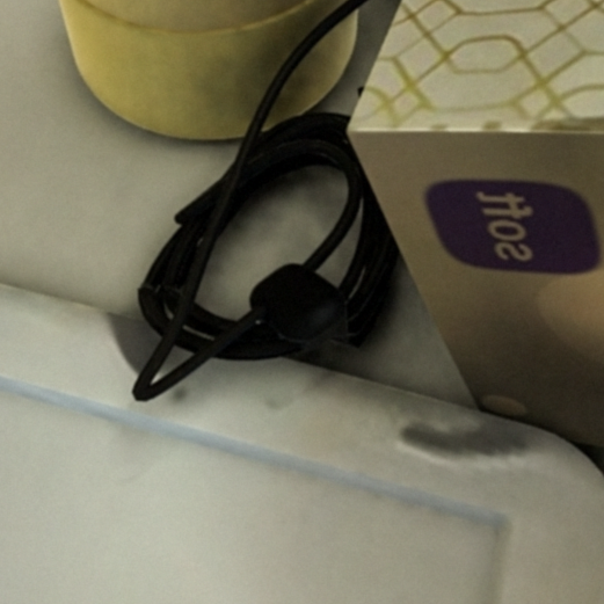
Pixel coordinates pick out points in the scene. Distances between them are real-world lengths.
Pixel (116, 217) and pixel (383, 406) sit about 9.9 cm from each other.
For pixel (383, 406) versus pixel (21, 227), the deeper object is pixel (21, 227).
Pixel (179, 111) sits 29.6 cm from the camera.
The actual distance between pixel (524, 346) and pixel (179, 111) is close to 12.9 cm.
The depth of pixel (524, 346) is 22.2 cm.
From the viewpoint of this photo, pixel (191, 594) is 23.9 cm away.
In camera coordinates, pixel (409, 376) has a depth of 27.4 cm.
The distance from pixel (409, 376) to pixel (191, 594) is 7.9 cm.
